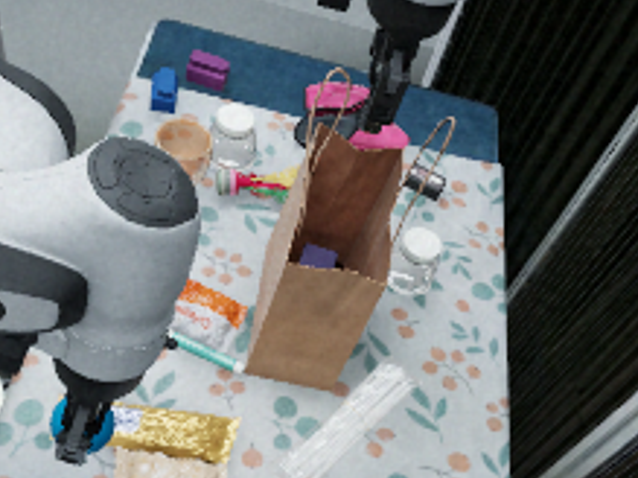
Input: Checking: how far is the colourful feather toy near [249, 182] from my camera right now? Answer in mm.
Output: ~1123 mm
Input: how far pixel [18, 298] from the white straws near [391, 377]
Answer in mm.
Output: ~588 mm
Input: Work out how far the brown paper bag near [327, 333] is from the camera's viewpoint. Answer in mm.
Output: ~874 mm
Input: What is the Euclidean distance between the brown paper bag near [327, 333] and the colourful feather toy near [249, 182]? Answer in mm.
Output: ~329 mm
Input: Depth of pixel [412, 301] from the viewer? Answer in mm.
Output: ~1080 mm
Input: Find the real distance, not the image one, between pixel [543, 252] and pixel [412, 301]. Answer in mm.
Output: ~407 mm
Input: Pixel [234, 42] and the white straws near [391, 377]: which is further from the camera?
Output: pixel [234, 42]
Input: Camera distance of pixel [202, 36]? Answer in mm.
Output: ~1351 mm
